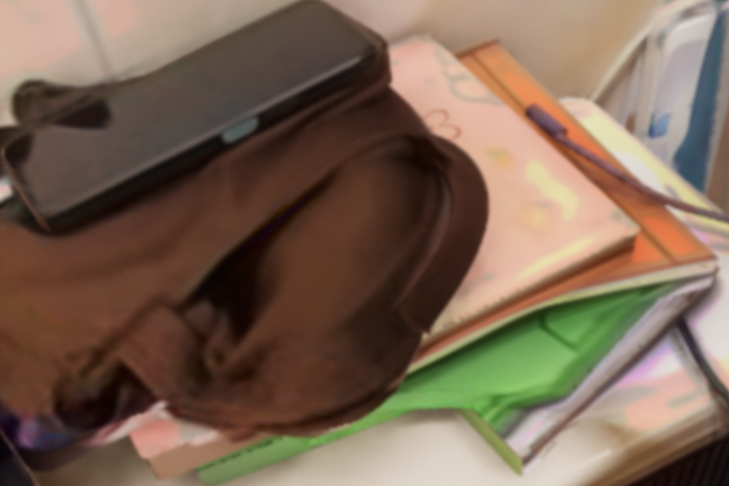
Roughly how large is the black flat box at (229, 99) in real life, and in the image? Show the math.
Physical span ≈ 17.0 cm
Endpoints: (26, 200), (371, 29)
Span in the image = √((371 − 26)² + (200 − 29)²) = 385 px
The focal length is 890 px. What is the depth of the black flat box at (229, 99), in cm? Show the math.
Distance = focal length × physical span ÷ span in the image = 890 × 17.0 ÷ 385 = 39.3 cm
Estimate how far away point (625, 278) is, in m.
0.39
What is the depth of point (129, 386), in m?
0.33
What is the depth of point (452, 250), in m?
0.34
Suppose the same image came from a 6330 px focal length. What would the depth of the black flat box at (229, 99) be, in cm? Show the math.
Distance = focal length × physical span ÷ span in the image = 6330 × 17.0 ÷ 385 = 279.5 cm
